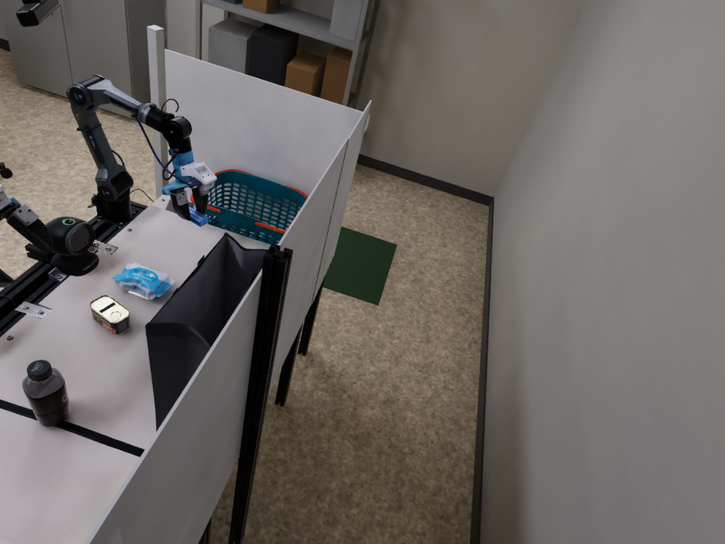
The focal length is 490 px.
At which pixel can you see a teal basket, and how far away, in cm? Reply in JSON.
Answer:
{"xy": [222, 211], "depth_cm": 162.7}

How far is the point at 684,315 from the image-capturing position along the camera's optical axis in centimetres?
105.9

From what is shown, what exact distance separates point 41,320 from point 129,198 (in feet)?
1.55

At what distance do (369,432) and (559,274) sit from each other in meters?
1.01

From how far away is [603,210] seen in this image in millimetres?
1662

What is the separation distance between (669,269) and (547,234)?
1.02m

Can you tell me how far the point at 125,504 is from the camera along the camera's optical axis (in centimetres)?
58.1

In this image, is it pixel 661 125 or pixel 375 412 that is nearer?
pixel 661 125

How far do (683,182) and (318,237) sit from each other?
0.95 meters

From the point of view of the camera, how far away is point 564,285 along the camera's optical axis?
1.79 meters

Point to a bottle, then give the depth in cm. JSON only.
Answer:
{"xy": [43, 399], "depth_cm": 96.1}

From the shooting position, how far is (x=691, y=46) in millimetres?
1423

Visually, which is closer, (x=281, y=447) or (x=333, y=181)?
(x=333, y=181)

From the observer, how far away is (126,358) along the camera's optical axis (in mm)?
1198

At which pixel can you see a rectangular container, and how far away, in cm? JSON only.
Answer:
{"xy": [111, 313], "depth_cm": 122.7}

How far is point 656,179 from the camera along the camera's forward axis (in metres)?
1.37

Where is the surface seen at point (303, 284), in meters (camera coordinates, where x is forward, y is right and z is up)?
(1.425, -0.169, -0.037)

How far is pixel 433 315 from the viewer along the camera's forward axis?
108.26 inches

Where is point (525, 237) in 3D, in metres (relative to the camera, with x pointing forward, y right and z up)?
(2.521, 0.833, 0.178)

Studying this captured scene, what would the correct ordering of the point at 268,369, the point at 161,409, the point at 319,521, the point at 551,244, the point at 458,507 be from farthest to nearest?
the point at 551,244 → the point at 458,507 → the point at 319,521 → the point at 268,369 → the point at 161,409

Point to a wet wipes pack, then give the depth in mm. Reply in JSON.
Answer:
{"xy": [141, 279], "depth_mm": 1321}
